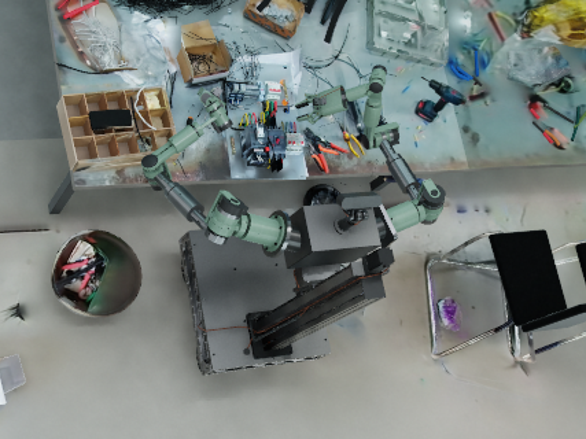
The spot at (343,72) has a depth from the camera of 14.9 feet.
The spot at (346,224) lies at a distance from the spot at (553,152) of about 5.3 feet.
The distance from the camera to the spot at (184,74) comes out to 13.8 feet.
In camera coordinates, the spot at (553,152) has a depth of 16.0 feet.
